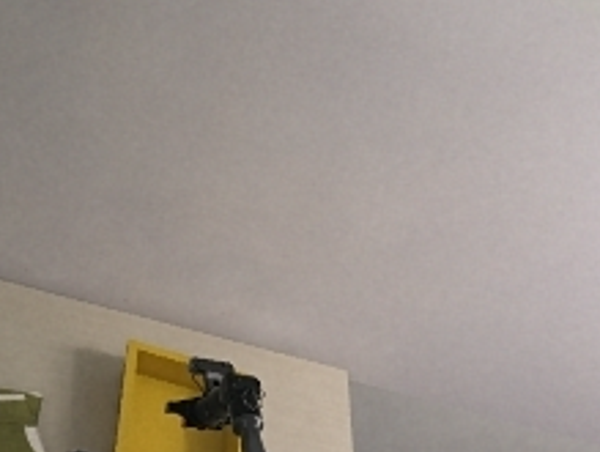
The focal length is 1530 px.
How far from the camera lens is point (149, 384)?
129.59 inches

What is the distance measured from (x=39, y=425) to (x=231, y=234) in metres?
0.566

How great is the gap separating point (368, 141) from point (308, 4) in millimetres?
357

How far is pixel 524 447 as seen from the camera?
3.812 m

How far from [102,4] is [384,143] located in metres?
0.636

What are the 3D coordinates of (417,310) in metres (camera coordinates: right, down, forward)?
(0.266, 0.192, 3.441)

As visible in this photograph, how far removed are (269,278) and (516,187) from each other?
57.7 centimetres

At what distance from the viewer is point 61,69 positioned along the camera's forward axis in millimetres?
2936

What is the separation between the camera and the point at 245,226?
127.51 inches

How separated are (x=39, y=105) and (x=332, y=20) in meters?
0.597

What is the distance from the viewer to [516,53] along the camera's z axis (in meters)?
2.937

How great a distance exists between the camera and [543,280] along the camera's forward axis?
3384mm

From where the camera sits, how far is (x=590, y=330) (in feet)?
11.499

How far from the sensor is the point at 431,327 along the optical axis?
3482mm

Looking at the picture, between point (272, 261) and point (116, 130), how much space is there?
48.6 cm

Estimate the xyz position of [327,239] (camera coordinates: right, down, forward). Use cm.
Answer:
(5.9, 2.9, 327.4)

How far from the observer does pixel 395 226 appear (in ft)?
10.667

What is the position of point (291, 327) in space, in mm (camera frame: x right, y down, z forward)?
(-19, 230, 3468)
